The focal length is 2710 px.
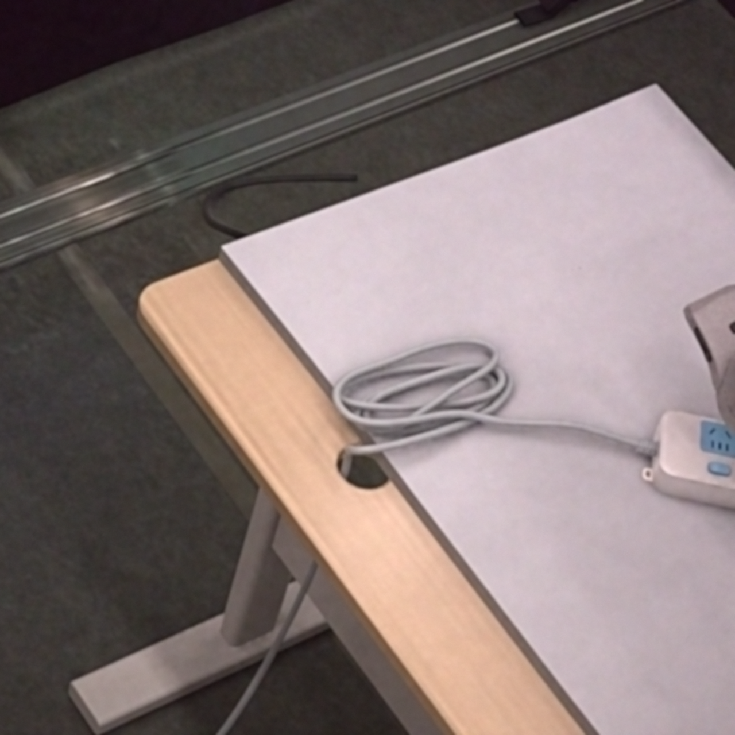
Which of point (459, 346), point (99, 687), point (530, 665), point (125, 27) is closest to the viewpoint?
point (530, 665)

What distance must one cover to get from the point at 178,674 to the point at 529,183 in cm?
67.4

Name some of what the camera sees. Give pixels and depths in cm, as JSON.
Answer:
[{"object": "grey coiled power cord", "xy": [375, 426], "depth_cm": 225.0}]

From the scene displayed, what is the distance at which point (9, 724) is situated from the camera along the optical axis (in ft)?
9.084

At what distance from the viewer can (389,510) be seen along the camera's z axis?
2.248 metres

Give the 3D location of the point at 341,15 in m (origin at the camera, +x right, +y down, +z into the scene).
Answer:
(-0.034, -0.459, 3.539)

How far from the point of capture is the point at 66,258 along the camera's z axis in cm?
318.1

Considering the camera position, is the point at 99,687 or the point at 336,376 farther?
the point at 99,687

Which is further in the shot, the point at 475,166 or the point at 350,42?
the point at 350,42

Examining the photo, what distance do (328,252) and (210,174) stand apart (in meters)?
0.915

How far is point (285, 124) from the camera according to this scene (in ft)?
11.038

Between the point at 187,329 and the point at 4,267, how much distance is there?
0.861 meters

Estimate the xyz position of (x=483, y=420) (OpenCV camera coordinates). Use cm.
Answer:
(9.7, 4.5, 228.8)

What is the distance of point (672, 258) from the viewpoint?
2474 millimetres

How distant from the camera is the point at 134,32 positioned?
3340 millimetres

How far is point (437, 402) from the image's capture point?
2281mm

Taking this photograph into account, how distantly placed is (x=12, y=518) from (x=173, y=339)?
676mm

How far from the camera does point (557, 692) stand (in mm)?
2158
